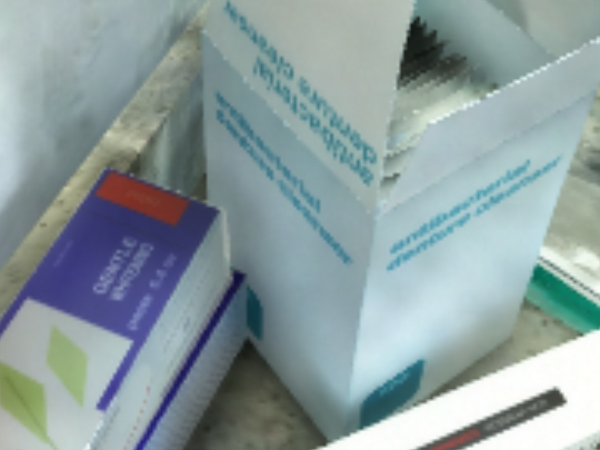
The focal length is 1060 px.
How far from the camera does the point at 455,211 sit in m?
0.362

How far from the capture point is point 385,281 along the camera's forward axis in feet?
1.190

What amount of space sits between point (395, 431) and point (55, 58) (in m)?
0.193

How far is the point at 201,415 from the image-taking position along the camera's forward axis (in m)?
0.457

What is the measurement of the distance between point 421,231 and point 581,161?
0.237 metres

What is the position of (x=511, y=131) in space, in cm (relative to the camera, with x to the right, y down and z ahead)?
(7.1, -3.1, 34.8)

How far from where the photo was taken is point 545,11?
372mm

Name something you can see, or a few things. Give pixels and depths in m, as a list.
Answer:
- denture cleanser box (318, 308): 0.398 m

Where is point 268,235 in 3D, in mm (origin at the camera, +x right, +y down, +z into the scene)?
(-12, 4, 409)

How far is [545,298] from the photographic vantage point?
0.498 metres

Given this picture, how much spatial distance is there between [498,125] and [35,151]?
18.7cm

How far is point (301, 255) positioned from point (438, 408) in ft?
0.281

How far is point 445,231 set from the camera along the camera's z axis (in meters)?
0.367

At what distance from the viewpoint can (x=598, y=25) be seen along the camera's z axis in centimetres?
35.2

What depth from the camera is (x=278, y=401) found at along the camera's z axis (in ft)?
1.524
